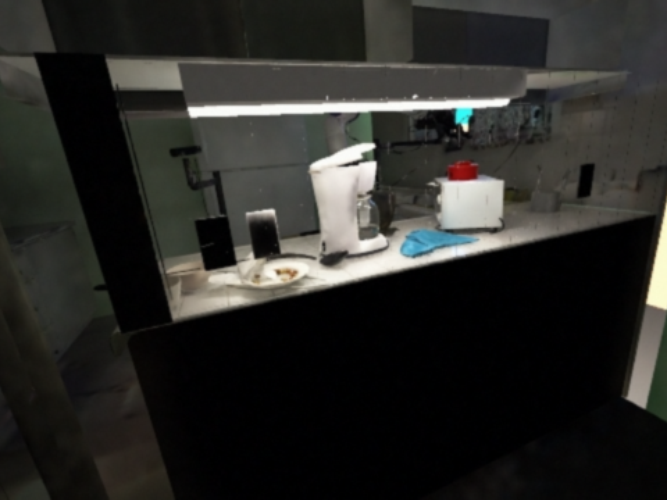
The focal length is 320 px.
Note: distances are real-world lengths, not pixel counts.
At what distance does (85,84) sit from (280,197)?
205.9cm

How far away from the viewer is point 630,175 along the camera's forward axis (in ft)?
4.413

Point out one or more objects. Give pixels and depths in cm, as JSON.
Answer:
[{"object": "blue cloth", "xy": [423, 238], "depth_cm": 113.3}, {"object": "crumpled white napkin", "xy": [250, 264], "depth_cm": 87.0}, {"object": "white coffee maker", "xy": [325, 181], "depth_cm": 96.5}, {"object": "white toaster oven", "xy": [470, 195], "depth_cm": 119.4}]

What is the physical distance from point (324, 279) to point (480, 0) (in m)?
1.032

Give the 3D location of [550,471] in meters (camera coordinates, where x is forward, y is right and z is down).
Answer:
(1.220, 0.866, 0.878)

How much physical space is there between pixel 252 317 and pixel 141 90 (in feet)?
2.181

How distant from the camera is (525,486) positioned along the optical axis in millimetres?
1177

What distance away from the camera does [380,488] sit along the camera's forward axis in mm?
1095

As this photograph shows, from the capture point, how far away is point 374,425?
3.343 ft

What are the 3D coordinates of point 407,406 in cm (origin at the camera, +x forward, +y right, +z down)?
(104.9, 25.2, 52.2)

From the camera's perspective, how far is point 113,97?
0.600 meters

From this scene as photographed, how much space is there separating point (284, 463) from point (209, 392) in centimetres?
34.0

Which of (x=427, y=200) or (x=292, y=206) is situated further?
(x=292, y=206)

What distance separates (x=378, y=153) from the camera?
2.010 meters

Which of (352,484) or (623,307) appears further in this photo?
(623,307)

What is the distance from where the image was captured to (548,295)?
116.2 cm

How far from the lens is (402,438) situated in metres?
1.075

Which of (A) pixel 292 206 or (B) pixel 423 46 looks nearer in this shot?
(B) pixel 423 46
